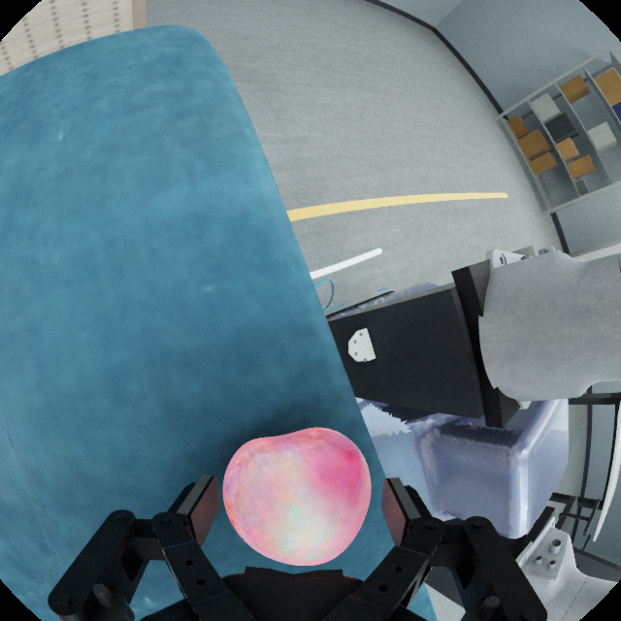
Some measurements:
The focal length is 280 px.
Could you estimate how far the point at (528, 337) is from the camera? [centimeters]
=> 19.1 cm
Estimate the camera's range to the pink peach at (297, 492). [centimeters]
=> 9.7 cm
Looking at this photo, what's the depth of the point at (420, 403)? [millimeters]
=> 324 mm
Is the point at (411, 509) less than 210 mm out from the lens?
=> yes
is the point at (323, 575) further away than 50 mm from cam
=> yes
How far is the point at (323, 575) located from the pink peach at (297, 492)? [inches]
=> 1.5 in
